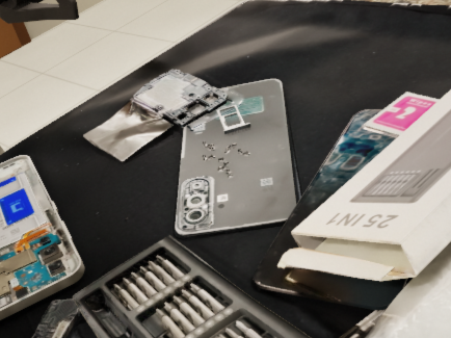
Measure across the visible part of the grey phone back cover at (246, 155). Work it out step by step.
Physical size ≈ 7.2 cm
Opposite edges: (180, 163), (289, 150)
Apparent size = √((289 - 180)² + (163 - 150)²) = 110 px
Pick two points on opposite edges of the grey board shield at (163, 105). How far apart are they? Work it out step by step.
Physical size ≈ 10.2 cm
Opposite edges: (93, 145), (206, 82)
Apparent size = √((206 - 93)² + (145 - 82)²) = 129 px
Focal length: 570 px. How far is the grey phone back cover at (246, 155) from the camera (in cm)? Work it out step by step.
Depth = focal length × physical size / apparent size = 570 × 7.2 / 110 = 37.3 cm
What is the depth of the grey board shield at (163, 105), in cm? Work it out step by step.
Depth = focal length × physical size / apparent size = 570 × 10.2 / 129 = 45.1 cm
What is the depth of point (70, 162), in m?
0.433
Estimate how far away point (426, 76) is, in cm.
39.3
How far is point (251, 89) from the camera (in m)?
0.434
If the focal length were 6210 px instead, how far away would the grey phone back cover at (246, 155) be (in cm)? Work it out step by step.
Depth = focal length × physical size / apparent size = 6210 × 7.2 / 110 = 406.5 cm
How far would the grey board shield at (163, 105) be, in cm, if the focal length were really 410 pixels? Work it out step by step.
Depth = focal length × physical size / apparent size = 410 × 10.2 / 129 = 32.4 cm
